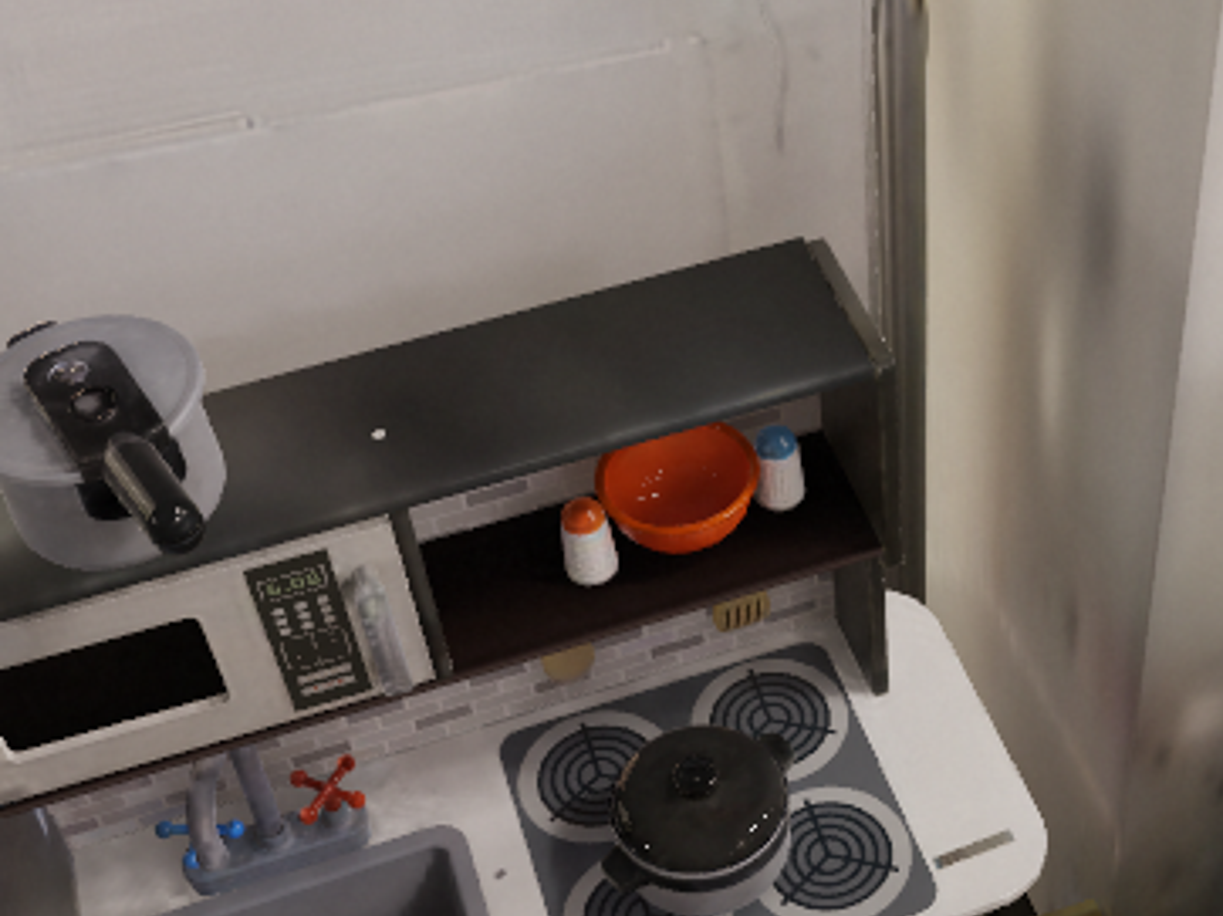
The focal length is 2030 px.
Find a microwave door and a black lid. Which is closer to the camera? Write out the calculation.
Microwave door: pixel (153, 670), depth ~ 120.6 cm
Black lid: pixel (690, 796), depth ~ 137.1 cm
Depths: 120.6 < 137.1
Closer: microwave door
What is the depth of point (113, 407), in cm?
108.4
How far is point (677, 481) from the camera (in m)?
1.388
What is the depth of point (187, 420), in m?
1.106
